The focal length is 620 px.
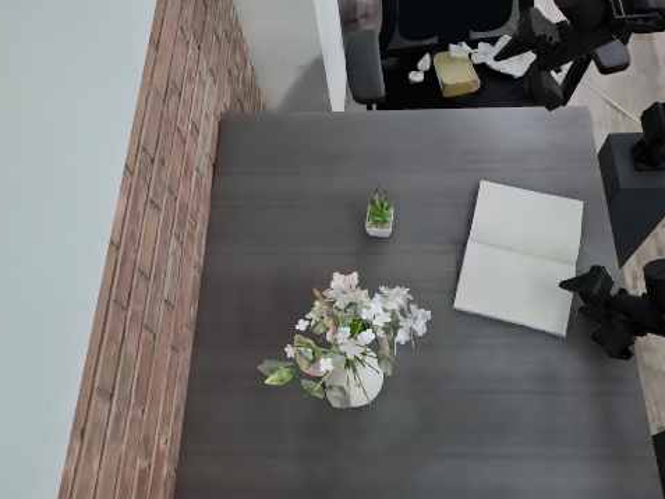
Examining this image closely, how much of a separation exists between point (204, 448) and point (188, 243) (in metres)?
0.378

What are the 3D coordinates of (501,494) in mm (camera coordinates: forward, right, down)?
(1061, 286, 413)

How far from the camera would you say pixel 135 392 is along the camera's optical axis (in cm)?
95.0

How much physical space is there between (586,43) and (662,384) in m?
1.286

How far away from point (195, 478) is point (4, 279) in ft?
2.653

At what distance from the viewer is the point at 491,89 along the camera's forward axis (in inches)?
70.98

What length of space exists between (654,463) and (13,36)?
1.119 metres

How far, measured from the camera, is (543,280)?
3.882 ft

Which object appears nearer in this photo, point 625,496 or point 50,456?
point 50,456

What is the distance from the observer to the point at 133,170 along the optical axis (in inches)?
37.51

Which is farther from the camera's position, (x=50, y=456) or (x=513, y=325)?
(x=513, y=325)

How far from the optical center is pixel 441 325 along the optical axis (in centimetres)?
119.0

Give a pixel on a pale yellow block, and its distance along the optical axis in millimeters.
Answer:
(452,80), 1763 millimeters

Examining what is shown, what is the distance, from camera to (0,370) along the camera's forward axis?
391 millimetres

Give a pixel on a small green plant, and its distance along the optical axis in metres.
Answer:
(374, 227), 1.237 metres

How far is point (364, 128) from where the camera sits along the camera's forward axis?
139.3 centimetres

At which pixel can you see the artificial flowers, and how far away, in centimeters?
(374, 331), 91.3 centimeters

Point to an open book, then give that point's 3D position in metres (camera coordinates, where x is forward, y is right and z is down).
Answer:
(531, 252), at (1.222, 0.396, 0.006)

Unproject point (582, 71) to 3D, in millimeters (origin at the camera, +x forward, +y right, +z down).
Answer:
(1630, 671, -478)

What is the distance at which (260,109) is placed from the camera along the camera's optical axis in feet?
6.224

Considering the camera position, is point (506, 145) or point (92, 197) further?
point (506, 145)
